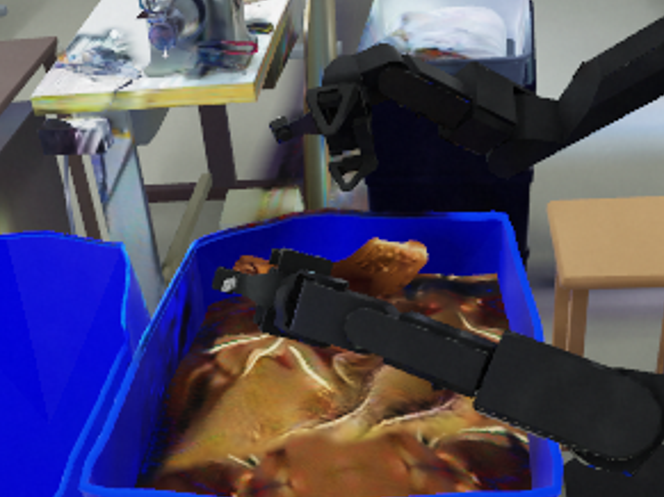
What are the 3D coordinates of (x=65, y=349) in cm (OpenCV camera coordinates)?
(-49.0, 18.6, 180.8)

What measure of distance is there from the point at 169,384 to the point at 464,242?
0.54 meters

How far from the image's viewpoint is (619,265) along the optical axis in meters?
2.03

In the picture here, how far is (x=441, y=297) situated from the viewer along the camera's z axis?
5.339 ft

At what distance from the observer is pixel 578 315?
2074mm

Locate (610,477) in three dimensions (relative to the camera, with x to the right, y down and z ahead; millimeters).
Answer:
(498, 414, 1845)

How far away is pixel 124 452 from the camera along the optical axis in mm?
1297

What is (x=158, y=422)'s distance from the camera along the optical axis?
142.2cm

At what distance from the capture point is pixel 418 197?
2.53 meters

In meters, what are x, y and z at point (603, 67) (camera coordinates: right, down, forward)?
(0.374, -0.249, 1.471)

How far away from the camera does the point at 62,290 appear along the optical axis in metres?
1.75

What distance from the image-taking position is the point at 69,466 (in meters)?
1.18

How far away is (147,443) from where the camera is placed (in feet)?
4.56
